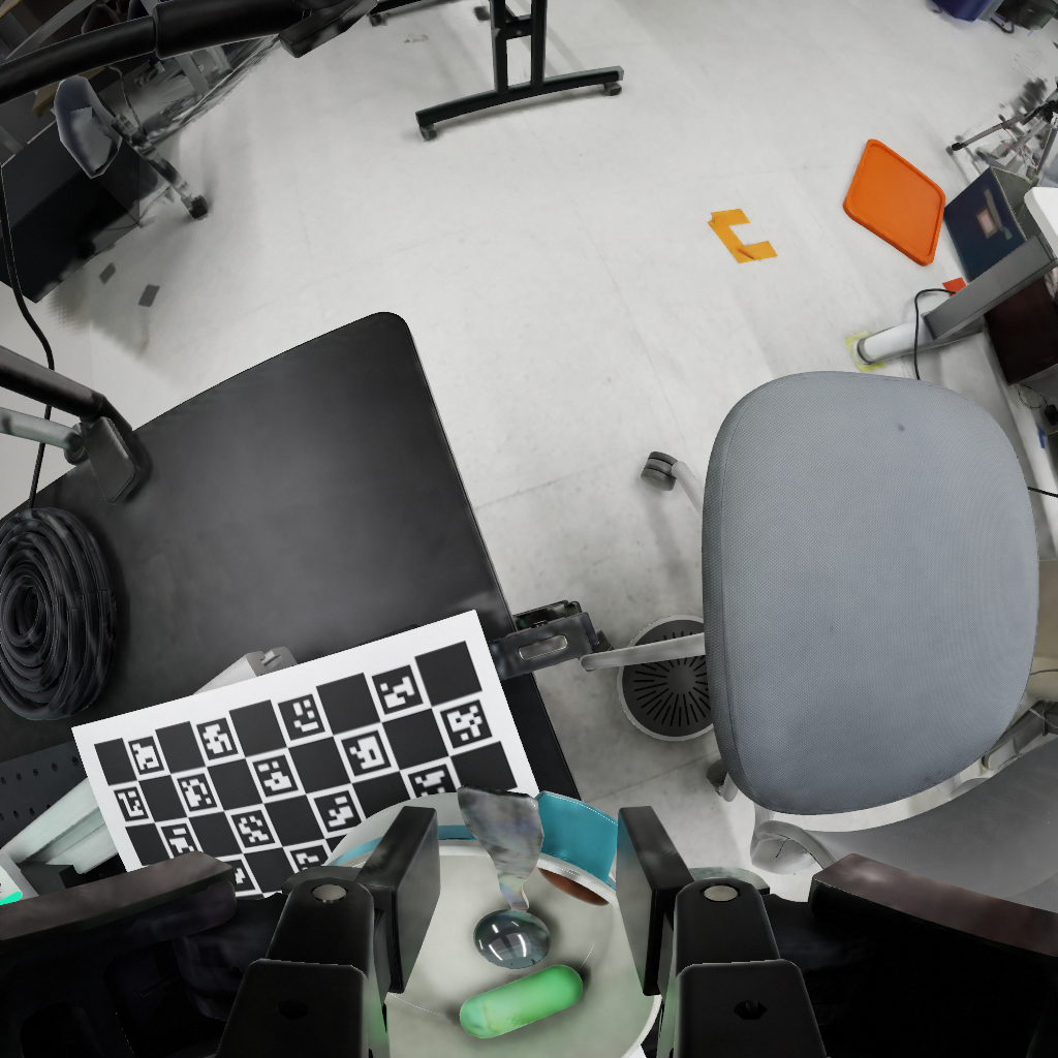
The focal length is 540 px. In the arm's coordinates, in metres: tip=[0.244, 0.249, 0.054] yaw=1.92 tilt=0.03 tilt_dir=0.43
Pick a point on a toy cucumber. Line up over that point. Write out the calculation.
Toy cucumber: pixel (546, 1000)
Going straight down, the gripper lands at: (525, 830)
Offset right in the picture ≈ 0.007 m
Offset up in the picture ≈ -0.108 m
Picture right, in the arm's axes = (cos(yaw), sin(yaw)) = (cos(1.92), sin(1.92)) = (-0.342, 0.940)
Picture up, in the arm's axes = (-sin(yaw), cos(yaw)) = (-0.940, -0.342)
Move = offset right × picture right + offset up × picture up = 0.007 × (-0.342, 0.940) + (-0.108) × (-0.940, -0.342) = (0.099, 0.044) m
Target = tip + move = (0.244, 0.249) + (0.099, 0.044) = (0.343, 0.293) m
Length of the move = √(0.099² + 0.044²) = 0.108 m
Lined up before moving (within 0.02 m)? 0.108 ≥ 0.02, so no
